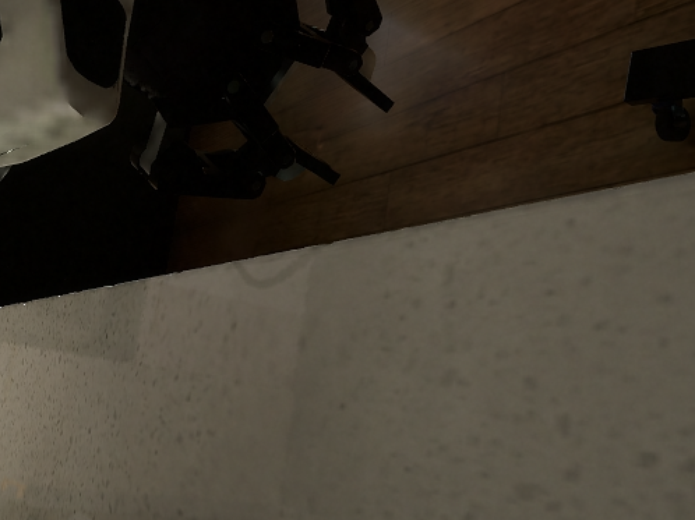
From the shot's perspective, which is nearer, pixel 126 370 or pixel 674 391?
pixel 674 391

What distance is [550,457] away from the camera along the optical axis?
0.18 m

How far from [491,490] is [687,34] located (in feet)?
4.22

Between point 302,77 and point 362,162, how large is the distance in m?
0.46

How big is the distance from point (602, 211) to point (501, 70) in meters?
1.53

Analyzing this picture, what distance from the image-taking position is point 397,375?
23.1 centimetres

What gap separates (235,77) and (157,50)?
5.0 centimetres

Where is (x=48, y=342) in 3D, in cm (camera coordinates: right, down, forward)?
(-17.5, 4.8, 50.2)

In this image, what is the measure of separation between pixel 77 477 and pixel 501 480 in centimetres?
28.3

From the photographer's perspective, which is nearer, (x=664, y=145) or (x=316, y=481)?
(x=316, y=481)

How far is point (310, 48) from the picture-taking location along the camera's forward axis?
378 millimetres

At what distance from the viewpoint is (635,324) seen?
172mm

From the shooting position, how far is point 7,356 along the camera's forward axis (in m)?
0.57

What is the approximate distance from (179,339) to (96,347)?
0.10 meters

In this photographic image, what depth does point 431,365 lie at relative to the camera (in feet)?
0.72

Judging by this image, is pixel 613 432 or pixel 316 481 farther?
pixel 316 481

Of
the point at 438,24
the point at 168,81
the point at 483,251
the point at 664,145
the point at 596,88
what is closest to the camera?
the point at 483,251

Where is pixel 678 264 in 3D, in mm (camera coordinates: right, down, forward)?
(66, 1, 167)

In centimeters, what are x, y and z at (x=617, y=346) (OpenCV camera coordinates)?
(5.6, 1.8, 17.4)

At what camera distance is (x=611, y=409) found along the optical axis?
172mm

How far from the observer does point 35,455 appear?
1.556ft

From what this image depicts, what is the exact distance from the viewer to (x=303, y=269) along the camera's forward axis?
0.933 ft

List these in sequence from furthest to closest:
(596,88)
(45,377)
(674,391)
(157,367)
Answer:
(596,88) > (45,377) > (157,367) > (674,391)
